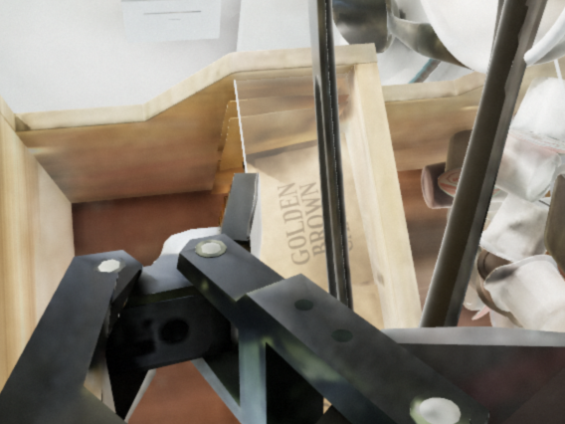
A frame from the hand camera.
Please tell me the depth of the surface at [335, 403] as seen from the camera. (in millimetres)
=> 81 mm
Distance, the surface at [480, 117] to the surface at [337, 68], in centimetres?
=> 7.5 cm
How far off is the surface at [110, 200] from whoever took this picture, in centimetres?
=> 36.4 cm
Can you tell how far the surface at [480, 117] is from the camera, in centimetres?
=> 15.9 cm
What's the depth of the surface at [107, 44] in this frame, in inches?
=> 29.4 in
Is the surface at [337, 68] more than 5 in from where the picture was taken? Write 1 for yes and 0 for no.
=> 1
